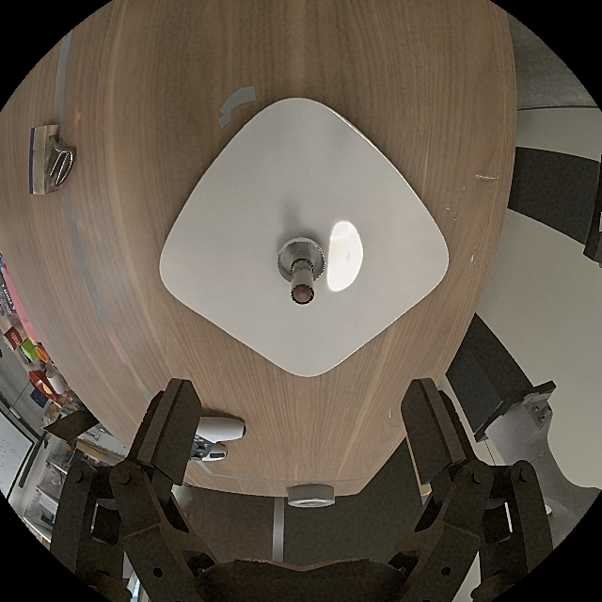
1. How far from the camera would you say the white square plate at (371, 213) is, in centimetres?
Approx. 18.4 cm.
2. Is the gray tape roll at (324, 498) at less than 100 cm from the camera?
Yes.
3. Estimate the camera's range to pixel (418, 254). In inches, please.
Approx. 7.5 in.
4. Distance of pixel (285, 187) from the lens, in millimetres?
Approx. 174 mm.
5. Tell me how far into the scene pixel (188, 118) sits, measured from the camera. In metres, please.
Approx. 0.145 m.
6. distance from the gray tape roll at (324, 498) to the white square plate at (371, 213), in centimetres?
Approx. 70.4 cm.
